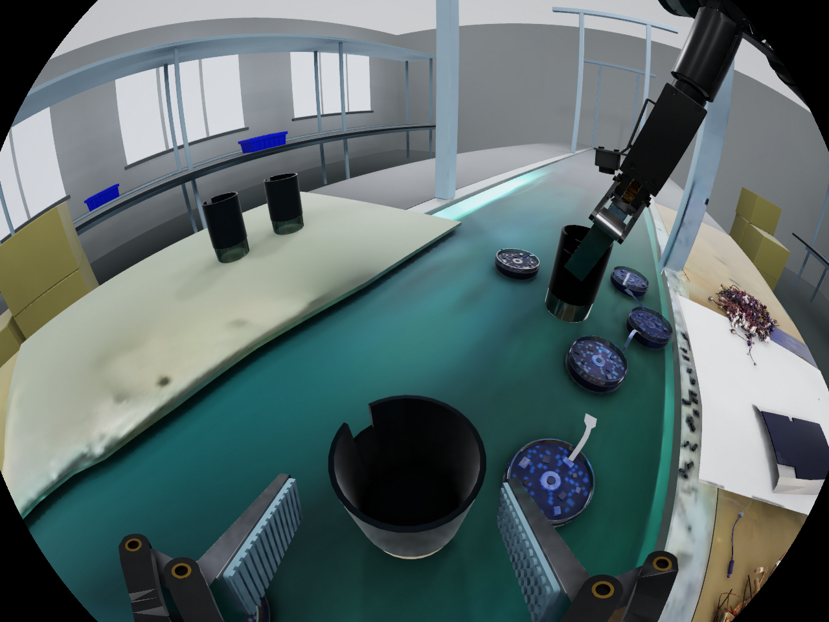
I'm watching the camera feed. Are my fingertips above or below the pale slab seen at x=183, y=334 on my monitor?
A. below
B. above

A.

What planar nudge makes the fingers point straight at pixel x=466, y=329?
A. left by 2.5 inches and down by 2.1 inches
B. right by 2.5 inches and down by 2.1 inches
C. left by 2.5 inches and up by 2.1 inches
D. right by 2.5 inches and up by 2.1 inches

D.

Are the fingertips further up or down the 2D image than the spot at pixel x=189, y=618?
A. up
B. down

A.

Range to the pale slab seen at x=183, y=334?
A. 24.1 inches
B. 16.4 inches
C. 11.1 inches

C.

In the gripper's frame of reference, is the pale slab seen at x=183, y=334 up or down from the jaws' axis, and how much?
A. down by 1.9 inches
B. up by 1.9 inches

B.

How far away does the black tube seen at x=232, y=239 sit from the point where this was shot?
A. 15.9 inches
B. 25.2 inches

A.

